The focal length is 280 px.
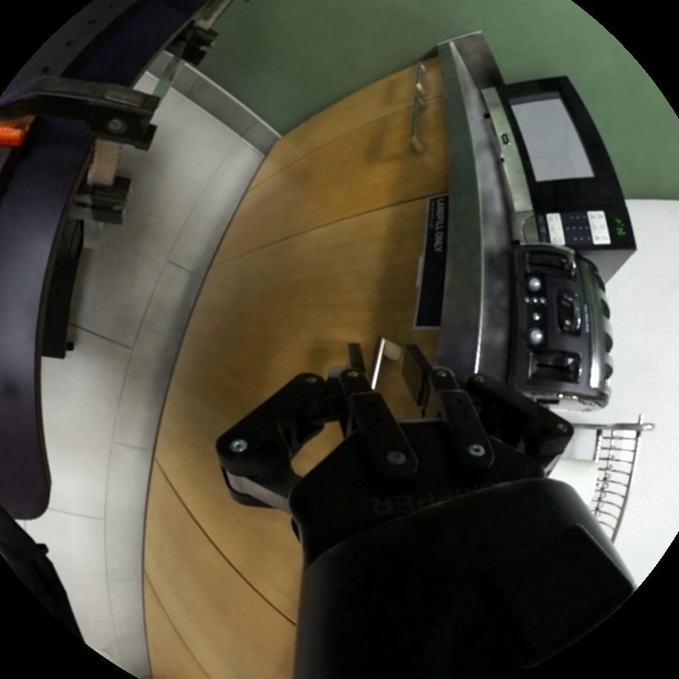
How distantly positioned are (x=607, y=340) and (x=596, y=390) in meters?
0.12

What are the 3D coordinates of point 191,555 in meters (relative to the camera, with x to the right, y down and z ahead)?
(-0.292, 0.443, 0.387)

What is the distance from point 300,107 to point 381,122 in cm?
50.1

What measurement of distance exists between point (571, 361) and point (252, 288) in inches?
23.06

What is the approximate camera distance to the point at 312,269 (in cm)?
41.7

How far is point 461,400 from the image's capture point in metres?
0.10

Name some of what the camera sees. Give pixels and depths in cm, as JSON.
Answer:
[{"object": "black microwave oven", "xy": [530, 135], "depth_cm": 39.0}, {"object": "metal dish rack", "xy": [599, 428], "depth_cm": 48.9}]

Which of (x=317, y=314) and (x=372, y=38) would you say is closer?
(x=317, y=314)

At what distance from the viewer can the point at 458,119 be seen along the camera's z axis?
28.5 cm

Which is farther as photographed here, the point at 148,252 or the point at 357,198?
the point at 148,252

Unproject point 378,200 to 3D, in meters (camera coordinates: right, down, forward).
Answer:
(0.060, -0.206, 0.376)

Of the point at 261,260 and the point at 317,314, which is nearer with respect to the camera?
the point at 317,314

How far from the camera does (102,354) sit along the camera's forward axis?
0.60 metres

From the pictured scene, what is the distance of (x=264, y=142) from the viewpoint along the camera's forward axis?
2.967ft

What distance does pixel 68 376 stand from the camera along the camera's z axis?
0.52 m

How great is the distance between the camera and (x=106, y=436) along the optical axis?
59.9 cm

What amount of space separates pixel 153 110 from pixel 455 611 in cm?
16.3

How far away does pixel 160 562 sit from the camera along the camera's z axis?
1.517 ft
